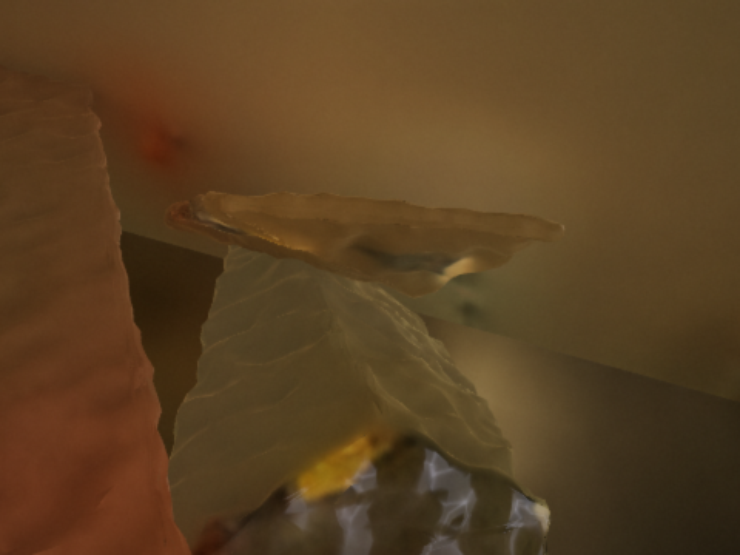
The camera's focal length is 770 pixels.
between the surface at (400,282) and the surface at (43,321) which is further from camera
=> the surface at (400,282)
between the thin tan shard at (355,239) and the surface at (201,457) which is further from camera
=> the thin tan shard at (355,239)
between the surface at (417,466) and the surface at (279,309) which is further from camera
=> the surface at (279,309)
between the surface at (327,526) and the surface at (208,389) which is further from camera
=> the surface at (208,389)
how far the surface at (279,309) from the thin tan shard at (355,239)
(Unit: centimeters)
=> 4.6 cm
Give me the direct distance from the surface at (400,282) to the surface at (201,457). (Unit: centimeters)
=> 14.2 cm
Measure how far the surface at (327,526) and the surface at (43,321) are from each other. (Unit: centimeters)
=> 10.5 cm
Using depth, how far is the surface at (208,389) from the surface at (417,466)? (Unit: centimeters)
=> 9.8 cm
